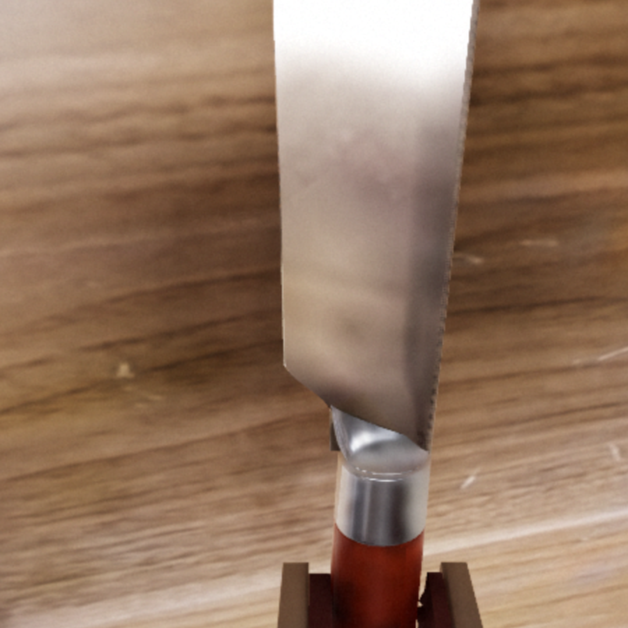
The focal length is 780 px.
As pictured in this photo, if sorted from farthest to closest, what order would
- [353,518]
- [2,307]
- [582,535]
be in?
[582,535], [2,307], [353,518]

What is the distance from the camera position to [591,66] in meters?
0.132

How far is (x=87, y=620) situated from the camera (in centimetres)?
18.8

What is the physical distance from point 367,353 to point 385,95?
1.13 inches

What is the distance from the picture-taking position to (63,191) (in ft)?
0.397

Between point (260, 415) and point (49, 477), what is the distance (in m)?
0.044

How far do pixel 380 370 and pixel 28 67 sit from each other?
66mm

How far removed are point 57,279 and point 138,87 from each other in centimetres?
3.6

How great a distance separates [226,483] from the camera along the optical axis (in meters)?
0.171

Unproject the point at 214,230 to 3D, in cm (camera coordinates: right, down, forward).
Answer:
(-1.7, -1.4, 13.2)

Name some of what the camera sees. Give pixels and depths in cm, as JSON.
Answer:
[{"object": "knife", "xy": [373, 76], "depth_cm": 6.7}]

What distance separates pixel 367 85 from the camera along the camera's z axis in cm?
6.7

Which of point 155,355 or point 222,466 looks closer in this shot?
point 155,355

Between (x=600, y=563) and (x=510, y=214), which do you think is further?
(x=600, y=563)

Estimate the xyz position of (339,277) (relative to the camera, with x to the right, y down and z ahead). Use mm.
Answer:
(3, -4, 79)

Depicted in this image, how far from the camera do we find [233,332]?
146 millimetres

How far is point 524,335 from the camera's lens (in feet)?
0.549

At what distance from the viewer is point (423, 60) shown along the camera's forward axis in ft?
0.217
